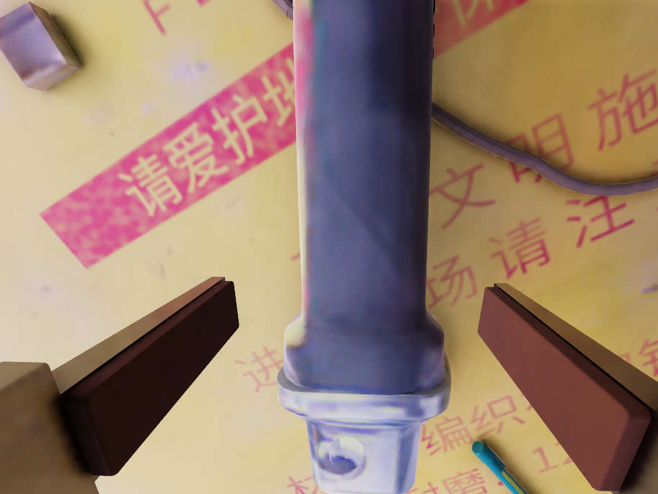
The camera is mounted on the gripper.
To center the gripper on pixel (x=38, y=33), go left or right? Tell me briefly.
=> Relative to my fingers, pixel (x=38, y=33) is on my left.
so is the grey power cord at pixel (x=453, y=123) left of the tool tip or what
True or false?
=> False
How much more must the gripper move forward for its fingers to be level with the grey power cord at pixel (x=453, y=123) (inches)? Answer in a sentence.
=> The fingertips would draw even with the grey power cord at pixel (x=453, y=123) after a forward move of 3.8 inches.
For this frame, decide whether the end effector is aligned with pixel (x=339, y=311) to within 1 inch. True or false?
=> True
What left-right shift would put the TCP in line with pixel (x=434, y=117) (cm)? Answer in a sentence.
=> The left/right gap between the gripper fingers and pixel (x=434, y=117) measures 3.9 centimeters to the right.
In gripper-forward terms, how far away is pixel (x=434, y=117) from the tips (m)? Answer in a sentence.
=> The gripper's remaining advance to be level with pixel (x=434, y=117) is 0.097 meters.
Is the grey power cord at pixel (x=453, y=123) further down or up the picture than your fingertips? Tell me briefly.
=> In the picture, the grey power cord at pixel (x=453, y=123) appears further up.
